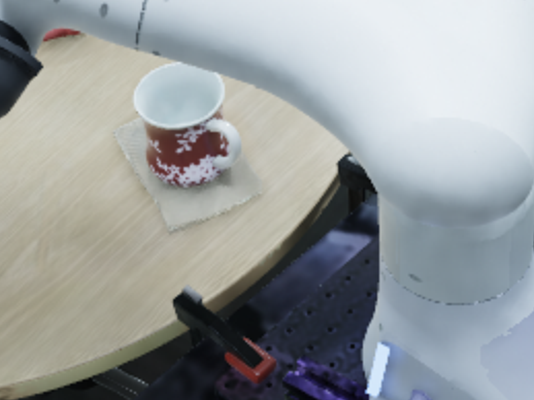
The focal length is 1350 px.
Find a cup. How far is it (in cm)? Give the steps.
Location: (182, 118)
Edge pixels: (167, 64), (204, 183)
Apparent size = √((204 − 167)² + (183 − 64)²) = 125 px
Physical size ≈ 12.8 cm
Depth = focal length × physical size ÷ apparent size = 1350 × 12.8 ÷ 125 = 138.2 cm
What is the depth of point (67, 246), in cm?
135.6
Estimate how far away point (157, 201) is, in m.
1.38
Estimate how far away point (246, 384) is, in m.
1.13
